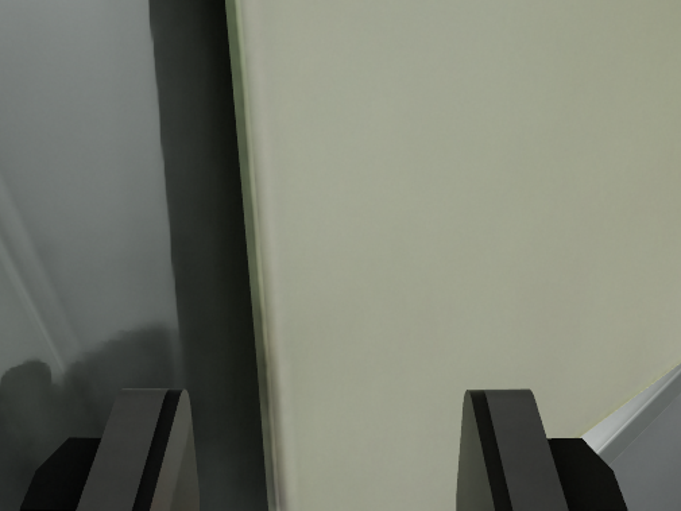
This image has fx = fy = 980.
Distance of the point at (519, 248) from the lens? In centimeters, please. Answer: Its depth is about 15.9cm.
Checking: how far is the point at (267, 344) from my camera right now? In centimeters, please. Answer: 12.6cm or so.
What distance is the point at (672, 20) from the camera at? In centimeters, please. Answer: Close to 16.7cm.
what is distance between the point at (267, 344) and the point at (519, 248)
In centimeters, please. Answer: Close to 5.2cm.
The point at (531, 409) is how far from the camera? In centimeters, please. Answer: 10.0cm or so.
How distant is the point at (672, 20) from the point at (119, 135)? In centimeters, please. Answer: Straight line: 10.1cm.
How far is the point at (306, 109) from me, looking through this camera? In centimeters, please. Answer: Maybe 11.7cm.
